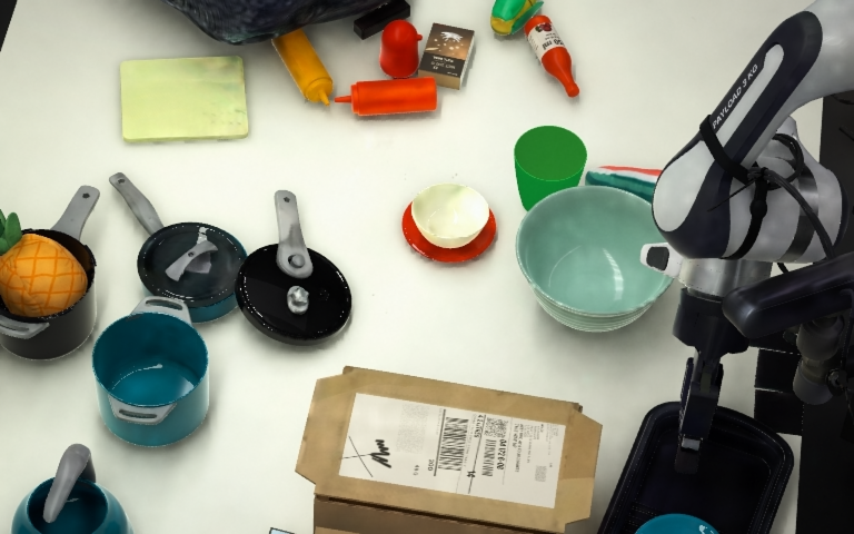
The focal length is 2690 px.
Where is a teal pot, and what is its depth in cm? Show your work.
Pixel: (174, 391)
Edge pixels: (147, 297), (154, 446)
Span in the image = sqrt((154 - 147)^2 + (446 - 297)^2) = 149 px
True span ≈ 14.8 cm
Distance from the camera = focal length * true span / span in the image = 2690 * 14.8 / 149 = 267.2 cm
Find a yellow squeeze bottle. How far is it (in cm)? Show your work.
Pixel: (318, 80)
Edge pixels: (292, 76), (320, 60)
Span in the image = sqrt((320 - 292)^2 + (76 - 60)^2) = 32 px
True span ≈ 3.6 cm
Distance from the camera = focal length * true span / span in the image = 2690 * 3.6 / 32 = 302.6 cm
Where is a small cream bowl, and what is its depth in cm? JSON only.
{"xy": [458, 208], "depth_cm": 285.3}
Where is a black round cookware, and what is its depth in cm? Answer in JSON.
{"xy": [318, 292], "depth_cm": 276.0}
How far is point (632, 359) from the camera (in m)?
2.757
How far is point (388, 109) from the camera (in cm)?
292.9
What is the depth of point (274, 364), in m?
2.734
